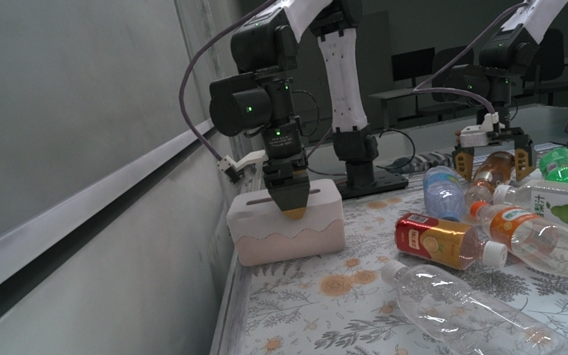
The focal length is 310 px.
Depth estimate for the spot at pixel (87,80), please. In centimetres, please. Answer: 36.4 cm
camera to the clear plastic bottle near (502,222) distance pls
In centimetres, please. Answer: 40.6 cm
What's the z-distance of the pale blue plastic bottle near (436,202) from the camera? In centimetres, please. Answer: 49.8 cm
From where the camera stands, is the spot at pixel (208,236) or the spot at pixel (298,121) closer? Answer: the spot at pixel (298,121)
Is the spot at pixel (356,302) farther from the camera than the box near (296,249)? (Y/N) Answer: N
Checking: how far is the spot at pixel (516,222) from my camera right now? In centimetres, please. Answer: 38.8 cm
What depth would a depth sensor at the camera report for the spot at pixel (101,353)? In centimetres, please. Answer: 30.0 cm
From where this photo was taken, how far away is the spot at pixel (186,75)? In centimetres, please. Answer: 45.6 cm
